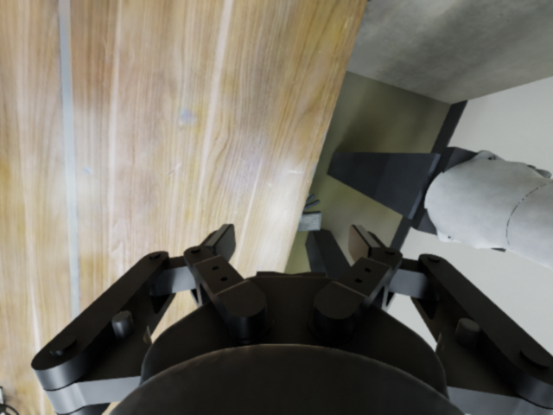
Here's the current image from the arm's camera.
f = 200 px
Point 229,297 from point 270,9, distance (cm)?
44.7 centimetres

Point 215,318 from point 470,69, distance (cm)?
124.2 centimetres

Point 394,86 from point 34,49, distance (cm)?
138.0 centimetres

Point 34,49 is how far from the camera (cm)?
36.8 centimetres

